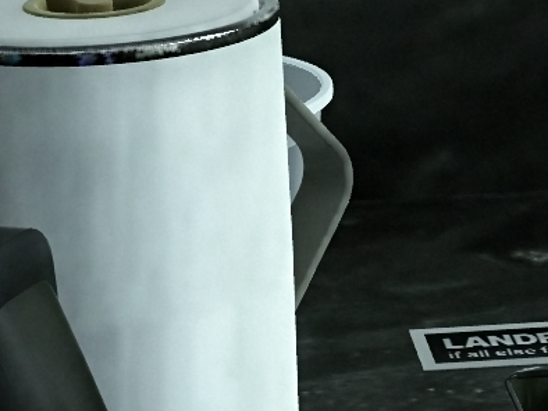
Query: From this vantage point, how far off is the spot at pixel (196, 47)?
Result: Approx. 39.4 centimetres.
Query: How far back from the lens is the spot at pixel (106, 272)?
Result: Approx. 40.1 centimetres.
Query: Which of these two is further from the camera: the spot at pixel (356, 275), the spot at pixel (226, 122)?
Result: The spot at pixel (356, 275).
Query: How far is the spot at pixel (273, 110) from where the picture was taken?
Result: Approx. 42.1 centimetres.
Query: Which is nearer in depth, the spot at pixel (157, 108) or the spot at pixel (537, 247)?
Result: The spot at pixel (157, 108).
